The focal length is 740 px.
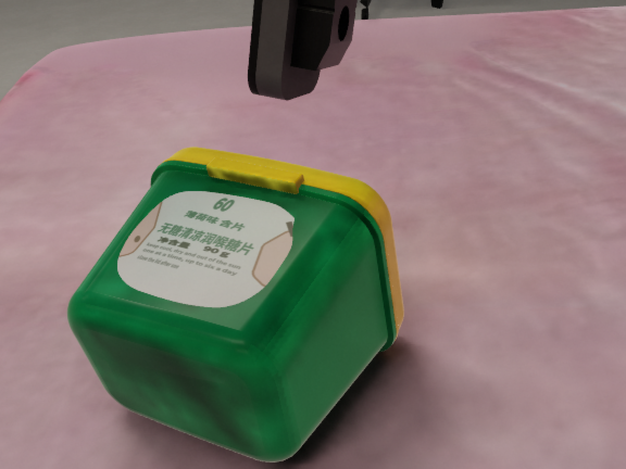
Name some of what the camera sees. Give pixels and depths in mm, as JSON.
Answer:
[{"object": "green box", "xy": [286, 298], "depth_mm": 205}]

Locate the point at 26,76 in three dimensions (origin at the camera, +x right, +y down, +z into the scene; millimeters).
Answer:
(-218, -121, 573)

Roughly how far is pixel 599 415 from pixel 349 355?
0.08 metres

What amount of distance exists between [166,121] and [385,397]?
286 mm

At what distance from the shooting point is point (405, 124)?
17.46 inches

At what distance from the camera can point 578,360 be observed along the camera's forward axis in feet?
0.84

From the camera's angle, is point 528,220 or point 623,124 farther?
point 623,124

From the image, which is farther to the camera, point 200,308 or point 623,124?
point 623,124

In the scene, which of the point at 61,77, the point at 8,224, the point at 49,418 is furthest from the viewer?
the point at 61,77

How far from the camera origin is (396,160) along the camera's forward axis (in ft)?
1.32

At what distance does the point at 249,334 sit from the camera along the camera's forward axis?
197 mm

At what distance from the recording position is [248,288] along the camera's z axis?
0.681 ft

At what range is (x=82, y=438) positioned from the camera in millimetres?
245

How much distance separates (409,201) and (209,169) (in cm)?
14.5

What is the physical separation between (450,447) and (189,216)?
109 millimetres

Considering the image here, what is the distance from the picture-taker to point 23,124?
0.49 metres

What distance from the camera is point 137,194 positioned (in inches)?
15.39

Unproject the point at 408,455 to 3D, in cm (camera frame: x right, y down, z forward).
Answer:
(2.9, 6.8, 22.7)
